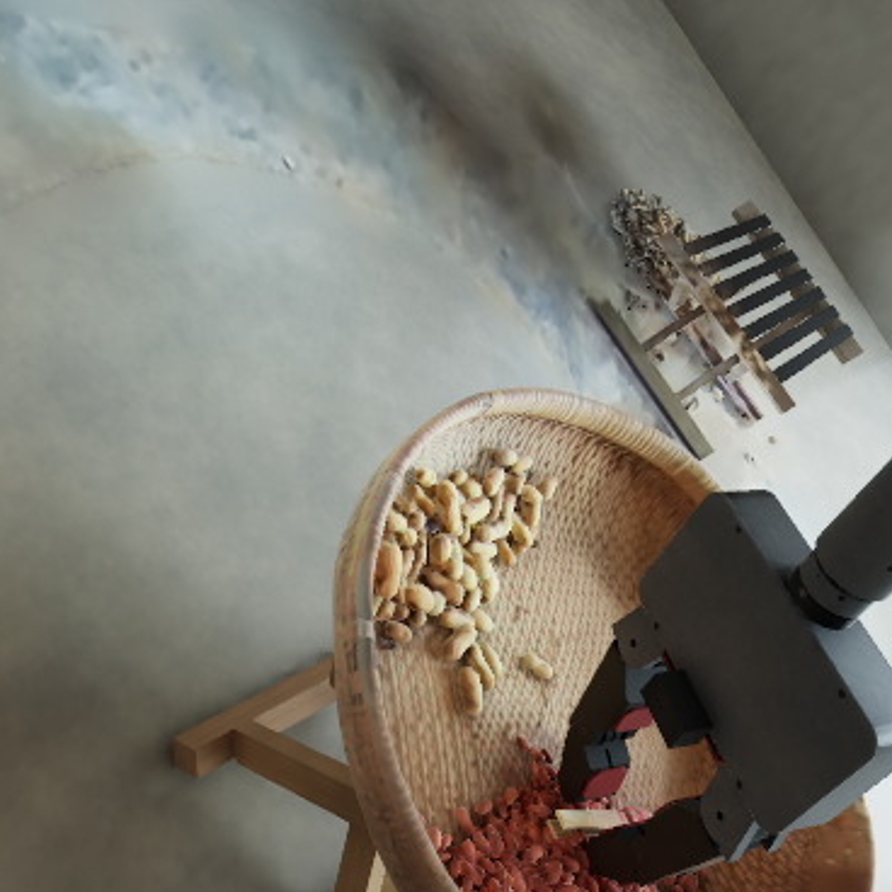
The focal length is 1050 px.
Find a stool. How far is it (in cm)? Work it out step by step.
Location: (699, 447)
Endpoints: (657, 240), (785, 413)
Size in the image = √((785 - 657)² + (413 - 240)²) = 215 px
Real size ≈ 33.3 cm
Depth = focal length · real size / size in the image = 1050 · 33.3 / 215 = 162.6 cm
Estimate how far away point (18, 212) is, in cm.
125.8
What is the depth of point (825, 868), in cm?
83.2
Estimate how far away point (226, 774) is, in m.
1.042
